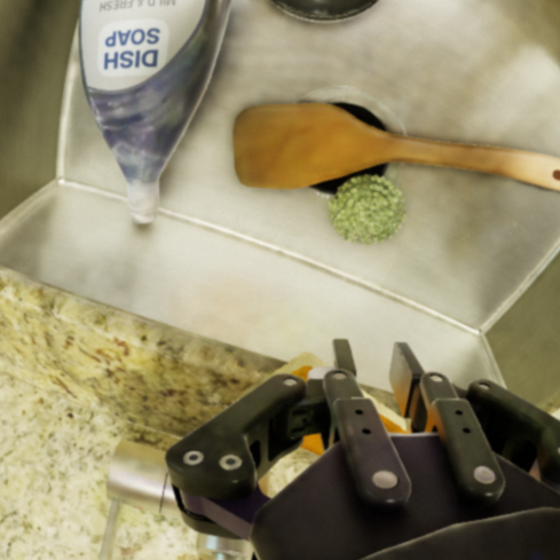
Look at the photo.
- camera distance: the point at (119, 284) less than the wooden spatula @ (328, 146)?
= Yes.
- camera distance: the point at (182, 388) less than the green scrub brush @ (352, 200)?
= Yes.
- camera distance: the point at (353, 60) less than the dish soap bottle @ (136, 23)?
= No.
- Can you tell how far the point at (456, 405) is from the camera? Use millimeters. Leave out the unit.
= 89
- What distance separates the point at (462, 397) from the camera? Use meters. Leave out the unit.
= 0.111
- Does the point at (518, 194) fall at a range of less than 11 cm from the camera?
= No.
